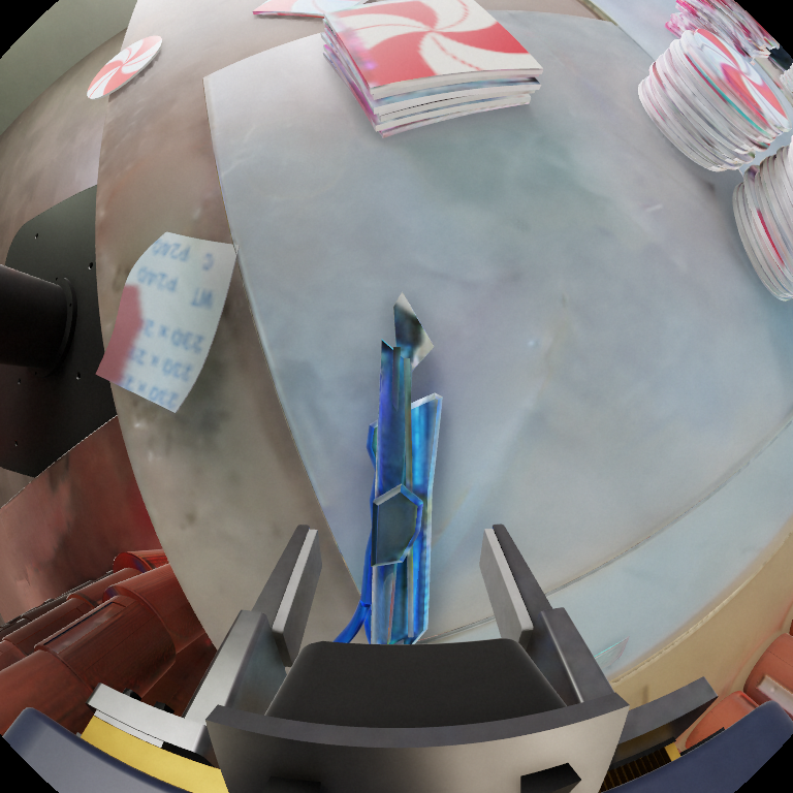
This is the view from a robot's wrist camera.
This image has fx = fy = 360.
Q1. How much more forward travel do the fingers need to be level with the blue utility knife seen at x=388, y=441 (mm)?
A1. 33 millimetres

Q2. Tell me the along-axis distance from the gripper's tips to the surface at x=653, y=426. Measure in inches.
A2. 2 inches

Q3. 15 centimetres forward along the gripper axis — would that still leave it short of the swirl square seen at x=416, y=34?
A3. no

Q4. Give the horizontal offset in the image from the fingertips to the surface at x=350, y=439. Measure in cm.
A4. 2 centimetres left

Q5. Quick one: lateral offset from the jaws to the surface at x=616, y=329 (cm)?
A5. 11 centimetres right

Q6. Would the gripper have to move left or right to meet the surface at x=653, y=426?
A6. right

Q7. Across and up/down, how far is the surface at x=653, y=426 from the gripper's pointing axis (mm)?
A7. 136 millimetres right / 29 millimetres up

